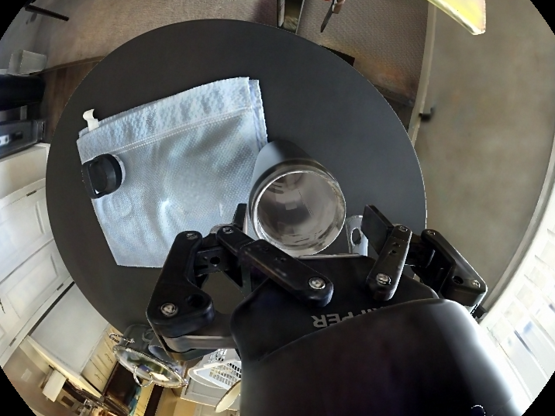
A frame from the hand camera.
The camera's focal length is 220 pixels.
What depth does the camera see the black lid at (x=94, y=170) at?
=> 12.2 in
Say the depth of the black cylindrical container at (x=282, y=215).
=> 10.4 in
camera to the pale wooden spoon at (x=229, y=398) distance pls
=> 12.8 in
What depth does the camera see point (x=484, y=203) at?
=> 20.3 in
